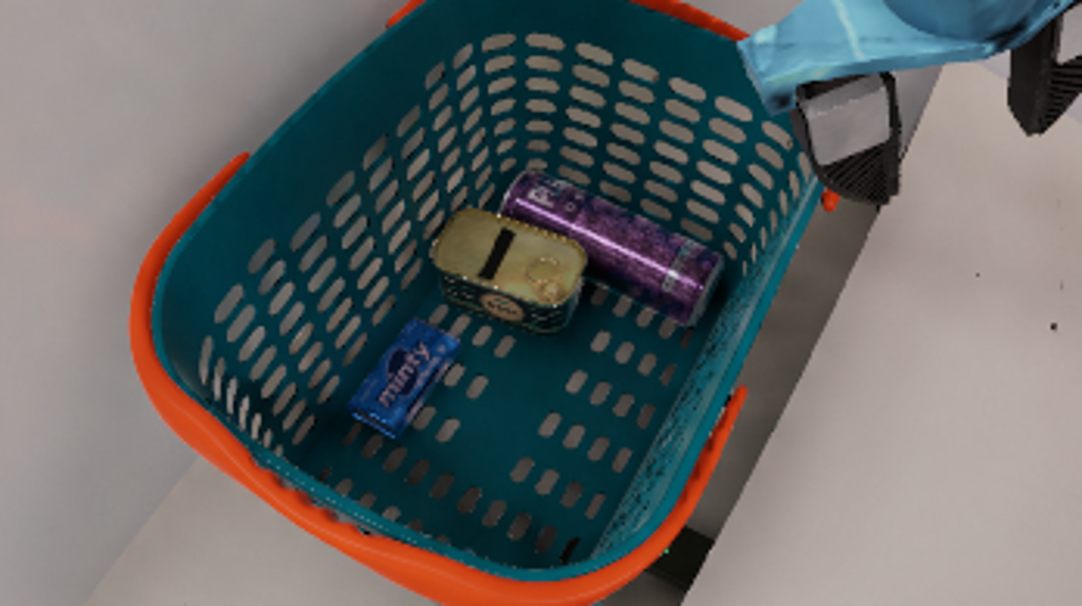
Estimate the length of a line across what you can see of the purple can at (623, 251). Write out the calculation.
True span ≈ 15.9 cm
Edge pixels: (507, 193), (711, 295)
Span in the image = √((711 - 507)² + (295 - 193)²) = 228 px
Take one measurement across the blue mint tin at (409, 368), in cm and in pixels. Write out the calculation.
True span ≈ 8.0 cm
Edge pixels: (370, 425), (438, 329)
Span in the image = √((438 - 370)² + (425 - 329)²) = 118 px
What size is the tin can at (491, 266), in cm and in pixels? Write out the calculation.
True span ≈ 10.4 cm
Edge pixels: (432, 247), (578, 295)
Span in the image = √((578 - 432)² + (295 - 247)²) = 154 px
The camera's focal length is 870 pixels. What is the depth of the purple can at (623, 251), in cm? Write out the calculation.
Distance = focal length · true span / span in the image = 870 · 15.9 / 228 = 60.7 cm
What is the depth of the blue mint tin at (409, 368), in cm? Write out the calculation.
Distance = focal length · true span / span in the image = 870 · 8.0 / 118 = 59.0 cm
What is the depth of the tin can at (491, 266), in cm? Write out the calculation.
Distance = focal length · true span / span in the image = 870 · 10.4 / 154 = 58.8 cm
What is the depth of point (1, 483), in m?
0.366
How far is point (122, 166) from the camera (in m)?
0.351
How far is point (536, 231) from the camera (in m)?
0.579
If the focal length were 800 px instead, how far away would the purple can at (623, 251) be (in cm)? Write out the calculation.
Distance = focal length · true span / span in the image = 800 · 15.9 / 228 = 55.8 cm
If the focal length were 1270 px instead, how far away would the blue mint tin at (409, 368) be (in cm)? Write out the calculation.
Distance = focal length · true span / span in the image = 1270 · 8.0 / 118 = 86.1 cm
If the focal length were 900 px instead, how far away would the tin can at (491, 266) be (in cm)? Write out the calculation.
Distance = focal length · true span / span in the image = 900 · 10.4 / 154 = 60.8 cm
